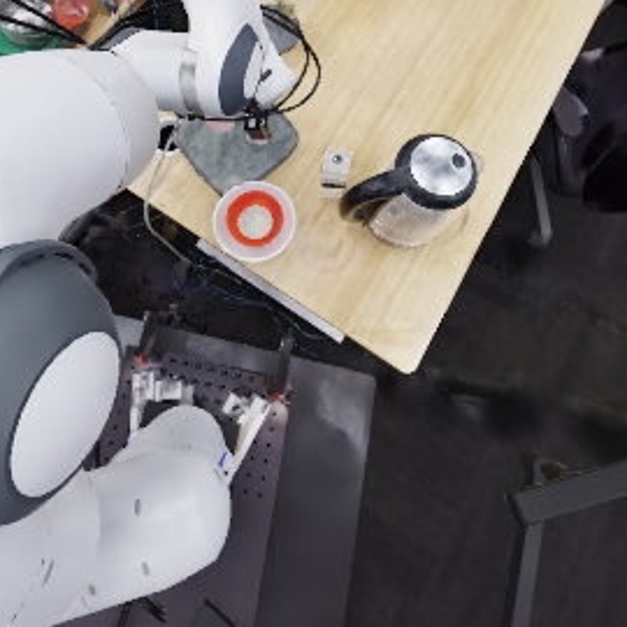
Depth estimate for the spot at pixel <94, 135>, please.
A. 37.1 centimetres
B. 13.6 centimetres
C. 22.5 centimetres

C

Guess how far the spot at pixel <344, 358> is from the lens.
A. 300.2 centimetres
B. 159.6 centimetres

B

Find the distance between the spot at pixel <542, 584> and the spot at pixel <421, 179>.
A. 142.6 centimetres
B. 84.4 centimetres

A

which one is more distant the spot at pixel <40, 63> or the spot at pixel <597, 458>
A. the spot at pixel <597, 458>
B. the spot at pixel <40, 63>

A

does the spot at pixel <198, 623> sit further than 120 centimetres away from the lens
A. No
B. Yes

A

